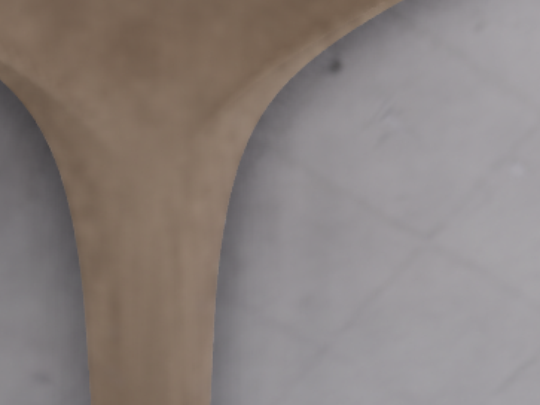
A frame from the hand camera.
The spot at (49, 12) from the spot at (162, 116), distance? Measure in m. Around 0.015 metres
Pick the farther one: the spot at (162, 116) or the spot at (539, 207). The spot at (539, 207)
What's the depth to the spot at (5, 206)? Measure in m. Around 0.115 metres
